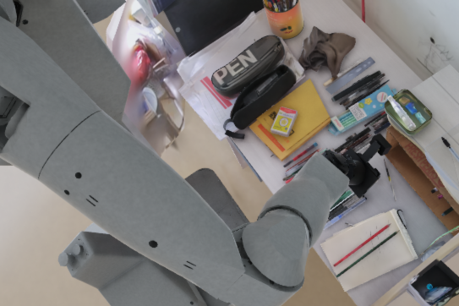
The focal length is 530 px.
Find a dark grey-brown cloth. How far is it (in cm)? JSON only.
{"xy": [325, 48], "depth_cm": 143.4}
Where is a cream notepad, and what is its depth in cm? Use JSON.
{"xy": [352, 236], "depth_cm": 127.8}
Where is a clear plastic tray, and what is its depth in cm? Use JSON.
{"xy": [436, 148], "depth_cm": 115.9}
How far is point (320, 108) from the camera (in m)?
1.409
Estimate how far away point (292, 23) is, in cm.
147.2
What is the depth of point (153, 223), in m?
0.618
